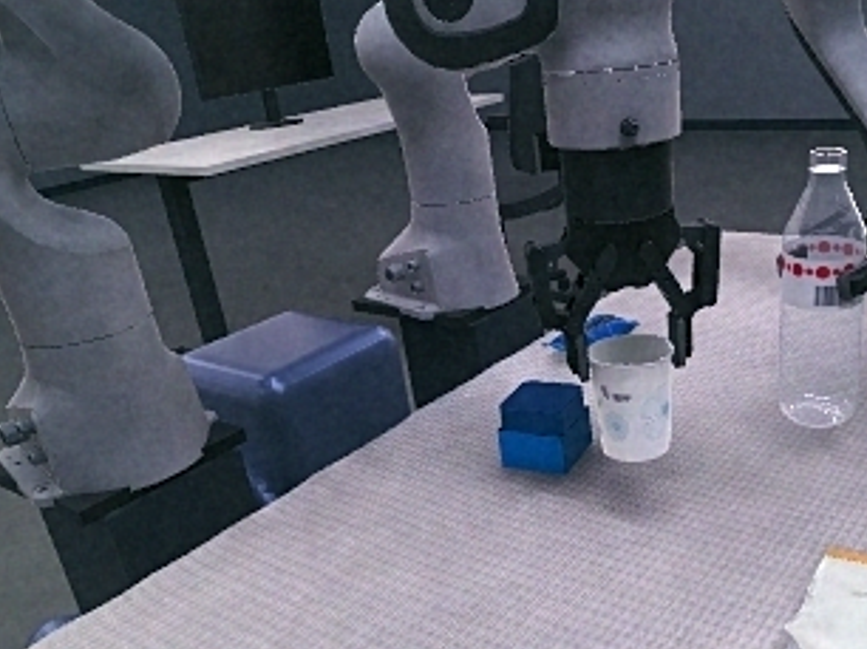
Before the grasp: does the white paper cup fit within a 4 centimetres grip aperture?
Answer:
no
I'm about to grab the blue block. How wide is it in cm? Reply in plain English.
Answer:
The blue block: about 8.5 centimetres.
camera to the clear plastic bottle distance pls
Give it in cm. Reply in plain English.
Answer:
The camera is 70.6 centimetres from the clear plastic bottle.
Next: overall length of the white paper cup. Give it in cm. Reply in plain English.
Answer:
Maybe 9.8 centimetres.
